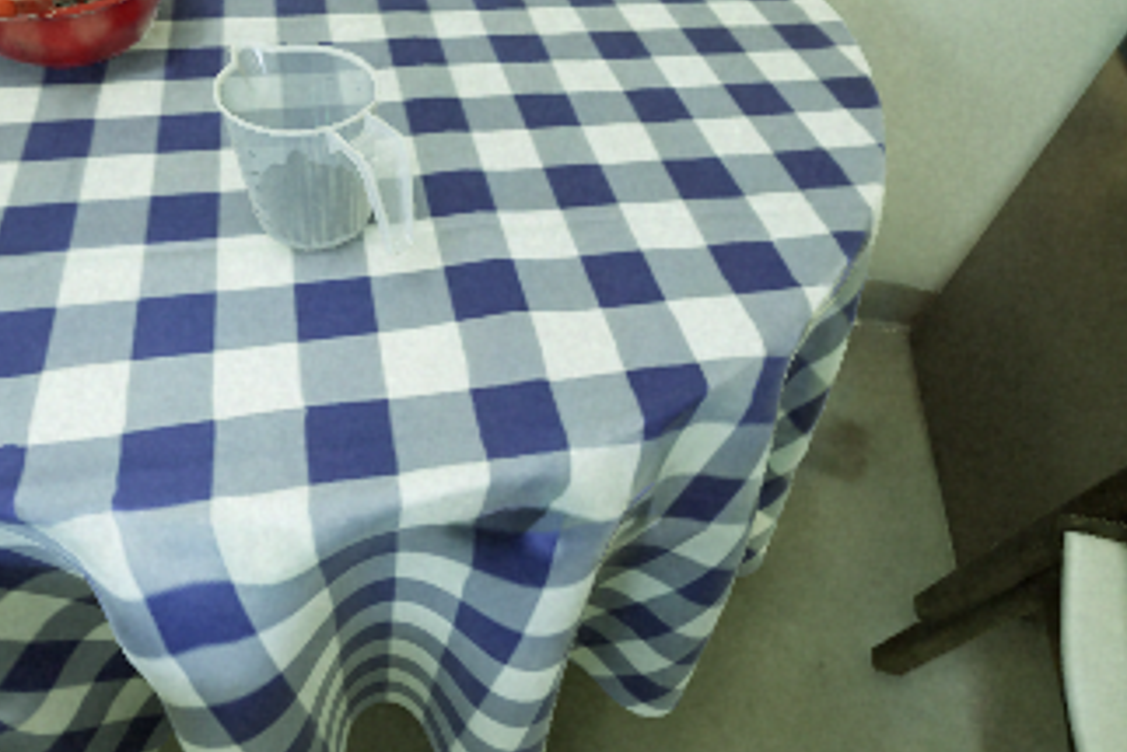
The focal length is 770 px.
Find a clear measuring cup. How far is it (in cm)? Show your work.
Position in the image: (316, 162)
Opposite edges: (284, 45), (351, 237)
Size in the image = √((351 - 284)² + (237 - 45)²) = 203 px
Real size ≈ 10.8 cm
Depth = focal length · real size / size in the image = 770 · 10.8 / 203 = 41.0 cm
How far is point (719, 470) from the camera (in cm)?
46.8
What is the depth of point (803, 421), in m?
0.654
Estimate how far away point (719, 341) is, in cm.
41.6
